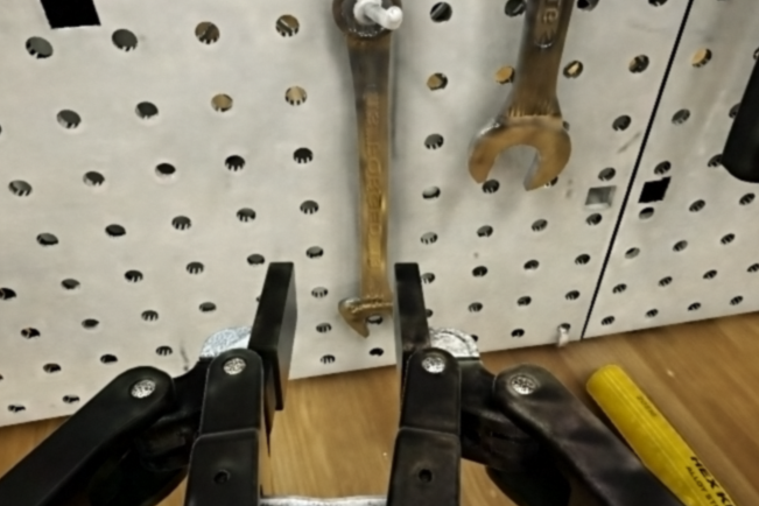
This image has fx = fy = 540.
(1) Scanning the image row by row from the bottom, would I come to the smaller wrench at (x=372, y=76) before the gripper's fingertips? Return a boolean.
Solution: False.
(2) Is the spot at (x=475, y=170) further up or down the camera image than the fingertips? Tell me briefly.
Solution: The spot at (x=475, y=170) is further up in the camera image.
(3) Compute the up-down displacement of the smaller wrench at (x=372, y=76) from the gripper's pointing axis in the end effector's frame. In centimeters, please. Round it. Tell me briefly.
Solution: I'd say 5 centimetres up.
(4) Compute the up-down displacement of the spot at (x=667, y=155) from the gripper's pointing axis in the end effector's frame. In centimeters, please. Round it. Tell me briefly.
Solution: I'd say 1 centimetre up.
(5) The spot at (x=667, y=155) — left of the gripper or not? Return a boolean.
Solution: False
